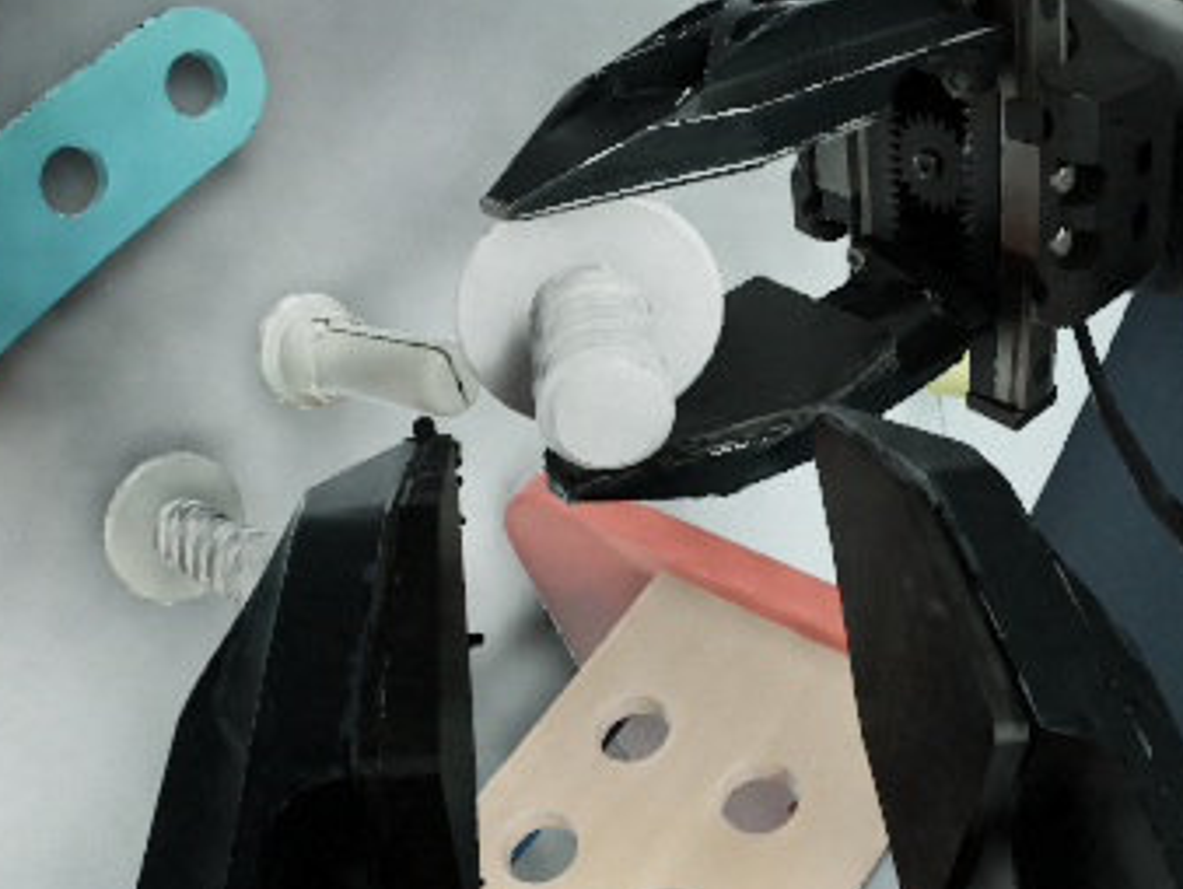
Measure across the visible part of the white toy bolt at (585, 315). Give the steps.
Actual size ≈ 3.4 cm
Edges: (469, 252), (696, 376)
Size in pixels = √((696 − 469)² + (376 − 252)²) = 259 px
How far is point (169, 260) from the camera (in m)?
0.233
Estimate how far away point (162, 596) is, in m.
0.237
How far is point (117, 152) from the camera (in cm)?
21.2
